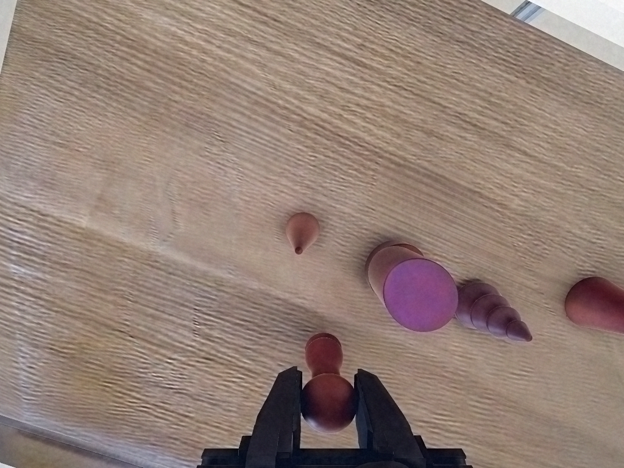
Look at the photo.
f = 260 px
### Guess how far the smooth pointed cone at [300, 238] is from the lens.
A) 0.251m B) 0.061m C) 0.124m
C

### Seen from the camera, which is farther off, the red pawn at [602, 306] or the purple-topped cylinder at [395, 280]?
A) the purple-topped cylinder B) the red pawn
B

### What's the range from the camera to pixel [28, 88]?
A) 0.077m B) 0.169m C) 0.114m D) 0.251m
B

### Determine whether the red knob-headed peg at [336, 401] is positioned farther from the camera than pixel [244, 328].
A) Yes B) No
B

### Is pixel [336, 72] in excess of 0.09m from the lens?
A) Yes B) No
A

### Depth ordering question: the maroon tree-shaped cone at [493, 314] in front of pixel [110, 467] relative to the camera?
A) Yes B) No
A

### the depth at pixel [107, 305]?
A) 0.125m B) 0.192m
B

